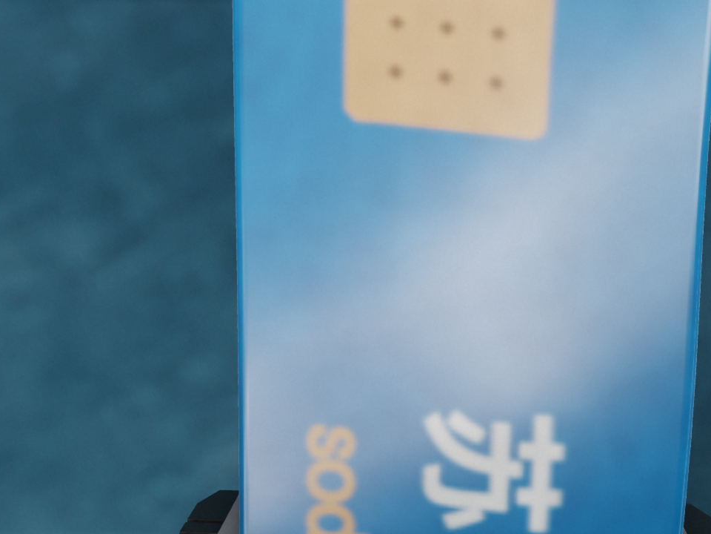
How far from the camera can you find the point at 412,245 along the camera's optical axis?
113 millimetres

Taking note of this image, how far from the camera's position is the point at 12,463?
0.879 ft

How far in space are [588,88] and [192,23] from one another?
0.156 meters

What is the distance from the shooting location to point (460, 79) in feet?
0.361

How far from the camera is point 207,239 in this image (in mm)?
256

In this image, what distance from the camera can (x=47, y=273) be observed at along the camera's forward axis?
259 mm

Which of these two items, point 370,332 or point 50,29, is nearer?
point 370,332

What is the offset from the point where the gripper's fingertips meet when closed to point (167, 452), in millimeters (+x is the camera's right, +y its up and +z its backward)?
(-60, -7, -116)

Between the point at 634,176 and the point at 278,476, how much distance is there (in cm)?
5.0

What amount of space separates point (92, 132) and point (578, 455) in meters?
0.170

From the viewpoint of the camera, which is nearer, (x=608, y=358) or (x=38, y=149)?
(x=608, y=358)

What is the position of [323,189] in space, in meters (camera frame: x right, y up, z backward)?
(-0.003, 0.008, -0.113)

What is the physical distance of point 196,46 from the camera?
24.8 cm

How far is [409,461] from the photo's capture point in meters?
0.117

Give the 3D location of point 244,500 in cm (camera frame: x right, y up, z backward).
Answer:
(-1.2, -2.6, -11.9)

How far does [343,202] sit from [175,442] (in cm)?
16.6

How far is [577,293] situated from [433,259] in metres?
0.016

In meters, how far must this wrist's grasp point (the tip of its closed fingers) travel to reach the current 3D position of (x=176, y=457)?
0.129

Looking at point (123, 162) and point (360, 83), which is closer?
point (360, 83)

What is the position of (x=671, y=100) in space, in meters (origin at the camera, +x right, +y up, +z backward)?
(0.032, 0.017, -0.108)

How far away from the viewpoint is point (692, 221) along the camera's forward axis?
110mm

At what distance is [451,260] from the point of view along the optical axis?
11.3 cm

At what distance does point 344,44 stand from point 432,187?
0.017 m

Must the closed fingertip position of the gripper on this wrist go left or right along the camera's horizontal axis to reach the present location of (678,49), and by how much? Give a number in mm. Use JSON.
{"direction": "right", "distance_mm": 19}

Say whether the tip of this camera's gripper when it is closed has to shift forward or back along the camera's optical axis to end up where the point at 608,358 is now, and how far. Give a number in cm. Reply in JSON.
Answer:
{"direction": "back", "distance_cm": 3.7}
